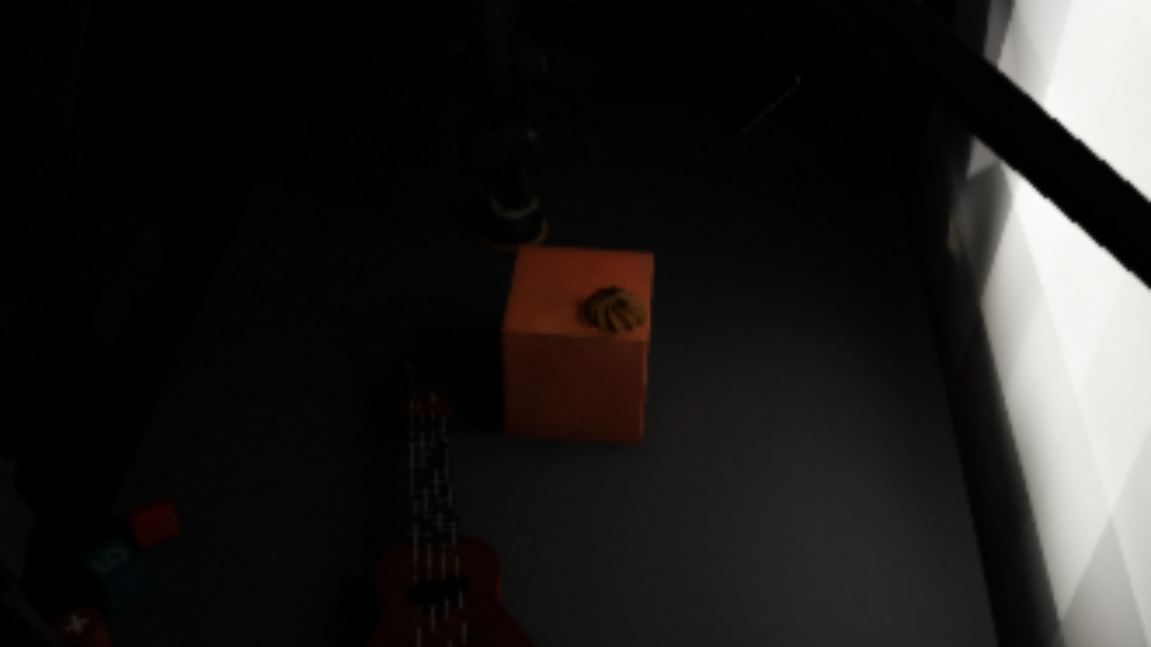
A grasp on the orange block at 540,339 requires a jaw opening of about 10.0 cm.
